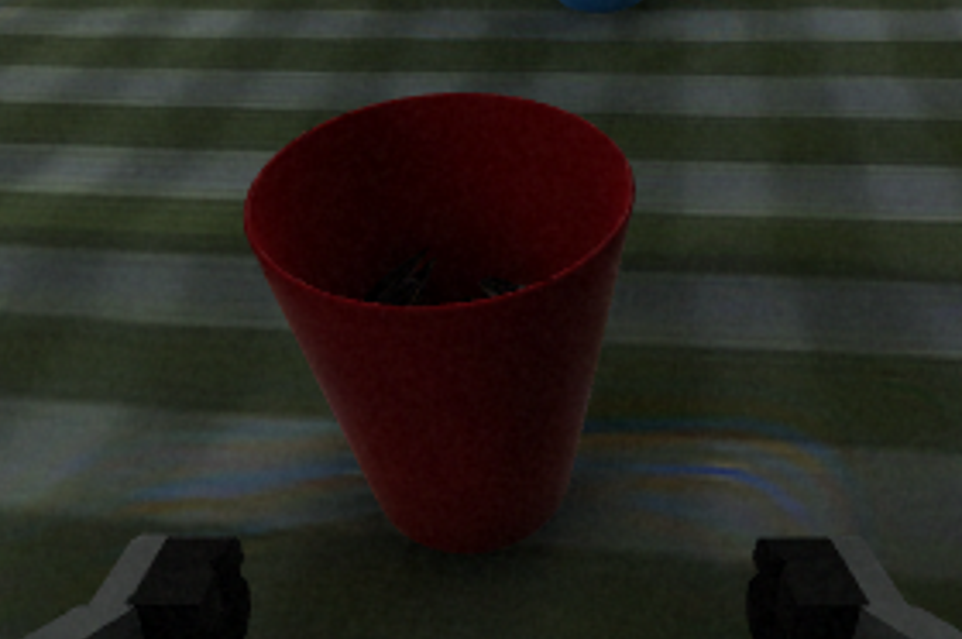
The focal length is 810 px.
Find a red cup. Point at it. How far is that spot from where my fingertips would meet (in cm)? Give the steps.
Where the fingertips would meet: at (498, 569), depth: about 12.6 cm
Red cup: at (472, 180), depth: about 17.3 cm
Forward = object depth - fingertip depth = 17.3 - 12.6 = 4.7 cm
Right of the fingertips: about -0.6 cm
Down from the fingertips: about -7.1 cm
Total distance = sqrt(forward^2 + right^2 + down^2) = sqrt(4.7^2 + (-0.6)^2 + (-7.1)^2) = 8.5 cm
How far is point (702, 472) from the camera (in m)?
0.194
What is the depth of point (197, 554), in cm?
11.5
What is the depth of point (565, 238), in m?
0.169
